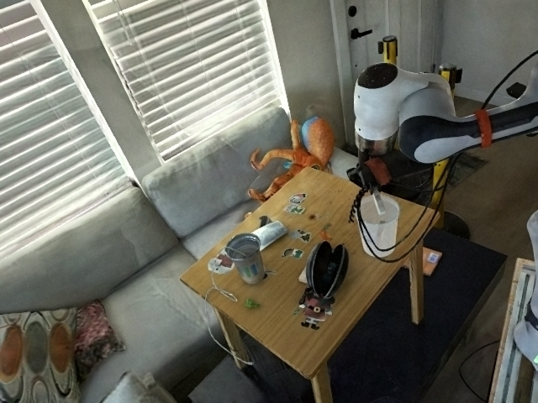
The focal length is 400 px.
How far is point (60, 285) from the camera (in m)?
1.77
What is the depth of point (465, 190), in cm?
251.7
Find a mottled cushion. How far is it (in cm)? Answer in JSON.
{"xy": [89, 337], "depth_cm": 169.6}
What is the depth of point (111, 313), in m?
1.82
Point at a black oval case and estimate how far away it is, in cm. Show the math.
Location: (316, 272)
Opposite edges: (306, 271), (344, 278)
Size in pixels = √((344 - 306)² + (278 - 271)²) = 39 px
True size ≈ 9.6 cm
Depth = focal length · true size / size in pixels = 400 · 9.6 / 39 = 98.5 cm
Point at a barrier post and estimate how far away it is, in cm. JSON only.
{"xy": [391, 45], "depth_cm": 207.9}
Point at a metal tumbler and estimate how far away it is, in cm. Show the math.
Location: (248, 270)
Opposite edges: (240, 233), (247, 282)
Size in pixels = √((247 - 240)² + (282 - 233)²) = 49 px
True size ≈ 13.8 cm
Depth = focal length · true size / size in pixels = 400 · 13.8 / 49 = 112.7 cm
